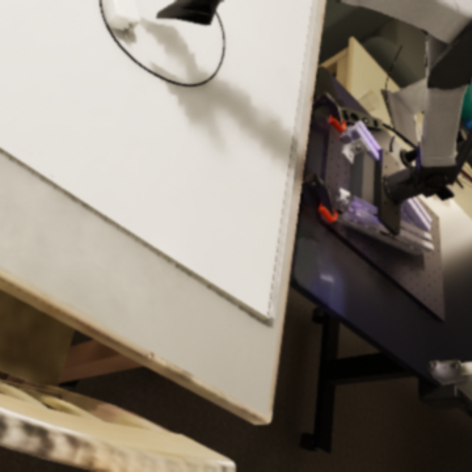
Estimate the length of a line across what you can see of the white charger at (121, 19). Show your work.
Real size ≈ 4.9 cm
Edge pixels: (107, 19), (140, 19)
Size in pixels = 140 - 107 = 33 px
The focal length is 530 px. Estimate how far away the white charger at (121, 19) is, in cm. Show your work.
Distance from the camera = focal length * real size / size in pixels = 530 * 4.9 / 33 = 78.7 cm
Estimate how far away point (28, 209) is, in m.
0.61
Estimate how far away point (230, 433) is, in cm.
169.1
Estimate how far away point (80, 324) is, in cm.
61.4
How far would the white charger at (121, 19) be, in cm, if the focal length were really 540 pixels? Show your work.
Distance from the camera = focal length * real size / size in pixels = 540 * 4.9 / 33 = 80.2 cm
